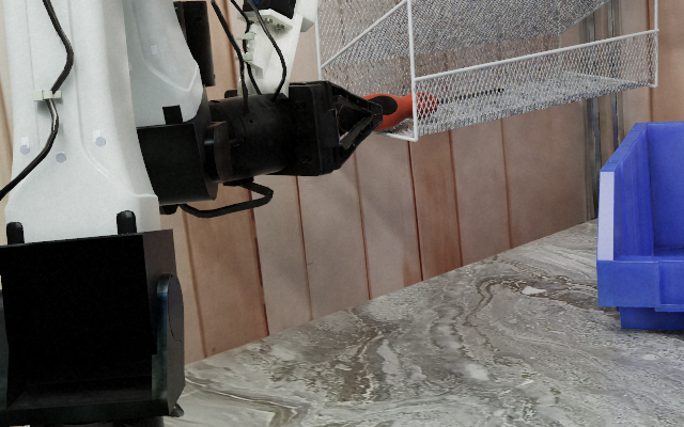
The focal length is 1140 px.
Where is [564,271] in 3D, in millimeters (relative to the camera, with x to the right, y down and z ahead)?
(188, 49, 963)

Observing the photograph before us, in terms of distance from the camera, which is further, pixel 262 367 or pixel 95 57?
pixel 262 367

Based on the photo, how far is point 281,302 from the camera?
3.309 ft

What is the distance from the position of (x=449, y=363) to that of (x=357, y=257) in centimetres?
29.3

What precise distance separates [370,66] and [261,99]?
251 mm

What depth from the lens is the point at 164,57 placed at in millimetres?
656

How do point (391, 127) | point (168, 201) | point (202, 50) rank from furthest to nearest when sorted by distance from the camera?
point (391, 127)
point (202, 50)
point (168, 201)

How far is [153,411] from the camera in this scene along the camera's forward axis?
0.513 metres

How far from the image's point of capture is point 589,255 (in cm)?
100.2

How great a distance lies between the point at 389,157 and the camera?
1.074 m

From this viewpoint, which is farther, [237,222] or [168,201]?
[237,222]

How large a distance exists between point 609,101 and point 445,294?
0.391 meters

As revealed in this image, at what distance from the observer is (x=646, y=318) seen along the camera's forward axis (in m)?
0.794

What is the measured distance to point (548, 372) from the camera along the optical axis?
0.745m

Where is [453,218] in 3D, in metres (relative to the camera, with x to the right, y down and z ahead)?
(0.111, 0.005, 1.134)

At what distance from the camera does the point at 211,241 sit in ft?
3.137

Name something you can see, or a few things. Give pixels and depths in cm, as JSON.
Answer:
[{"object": "white wire basket shelf", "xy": [424, 129], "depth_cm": 93.2}]

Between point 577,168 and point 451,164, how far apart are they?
185 mm
